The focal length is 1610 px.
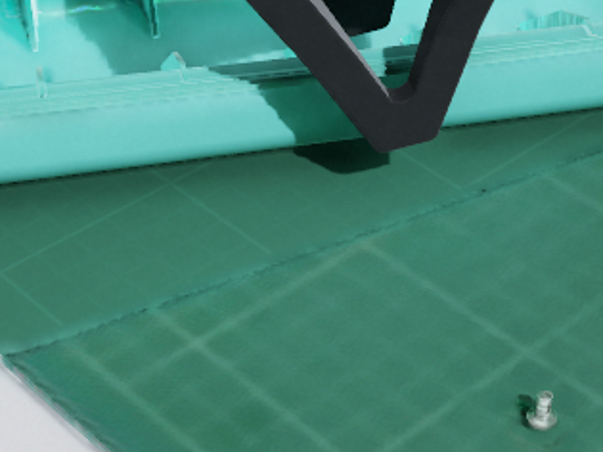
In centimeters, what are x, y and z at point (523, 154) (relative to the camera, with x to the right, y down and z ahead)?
(5.5, -1.8, 40.1)

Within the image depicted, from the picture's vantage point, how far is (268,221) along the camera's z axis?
1.248ft

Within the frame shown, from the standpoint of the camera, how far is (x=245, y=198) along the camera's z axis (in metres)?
0.387

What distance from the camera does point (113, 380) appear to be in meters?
0.338

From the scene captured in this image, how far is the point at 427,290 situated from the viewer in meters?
0.360

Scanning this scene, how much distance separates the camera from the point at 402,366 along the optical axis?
0.341 meters

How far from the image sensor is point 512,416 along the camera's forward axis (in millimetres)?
329

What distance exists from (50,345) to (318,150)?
9.2 cm

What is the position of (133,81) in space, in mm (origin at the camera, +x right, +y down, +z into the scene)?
(-38, -33, 367)

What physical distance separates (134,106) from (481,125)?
0.306 feet

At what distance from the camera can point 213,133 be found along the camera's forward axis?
0.382m

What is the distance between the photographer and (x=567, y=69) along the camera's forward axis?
390 millimetres

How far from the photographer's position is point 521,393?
334mm

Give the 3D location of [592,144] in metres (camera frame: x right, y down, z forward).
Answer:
(0.073, -0.020, 0.404)
